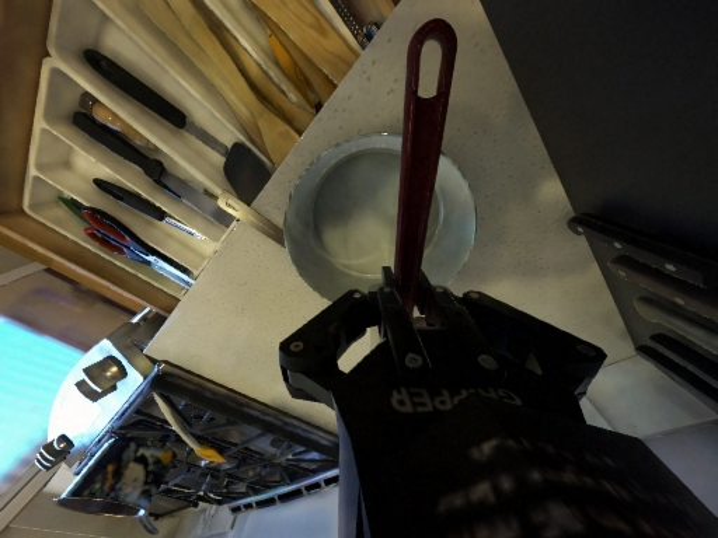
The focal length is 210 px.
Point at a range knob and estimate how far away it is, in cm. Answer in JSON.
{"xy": [117, 371], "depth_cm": 38.4}
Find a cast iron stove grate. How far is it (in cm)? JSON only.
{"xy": [265, 489], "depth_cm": 71.4}
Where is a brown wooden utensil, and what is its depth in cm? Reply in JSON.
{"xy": [320, 93], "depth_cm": 27.1}
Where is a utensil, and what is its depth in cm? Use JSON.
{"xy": [415, 210], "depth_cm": 12.1}
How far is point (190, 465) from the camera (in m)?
0.678
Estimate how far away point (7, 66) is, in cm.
24.7
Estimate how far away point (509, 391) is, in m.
0.069
